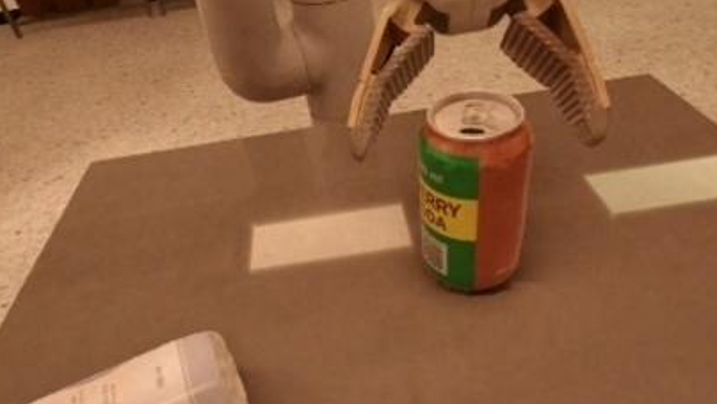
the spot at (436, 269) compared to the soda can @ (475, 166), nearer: soda can @ (475, 166)
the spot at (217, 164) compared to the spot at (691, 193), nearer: spot at (691, 193)
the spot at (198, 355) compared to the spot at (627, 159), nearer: spot at (198, 355)
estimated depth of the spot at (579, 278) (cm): 34.4
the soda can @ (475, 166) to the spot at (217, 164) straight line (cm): 31.0
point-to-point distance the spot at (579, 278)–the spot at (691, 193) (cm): 13.4
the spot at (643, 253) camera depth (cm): 35.4
